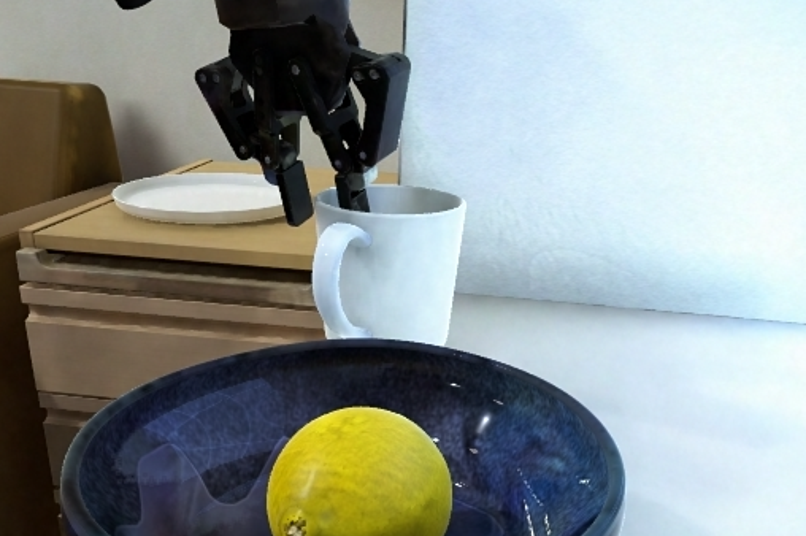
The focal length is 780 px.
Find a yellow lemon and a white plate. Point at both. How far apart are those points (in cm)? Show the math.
Yellow lemon: pixel (349, 506), depth ≈ 24.6 cm
White plate: pixel (265, 197), depth ≈ 111.8 cm
Difference in the image plane ≈ 33.1 cm
Depth difference = 111.8 − 24.6 = 87.2 cm
Total distance = √(difference in the image plane² + depth difference²) = √(33.1² + 87.2²) = 93.3 cm
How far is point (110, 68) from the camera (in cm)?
157.7
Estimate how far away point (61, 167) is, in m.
1.316
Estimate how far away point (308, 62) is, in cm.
43.2
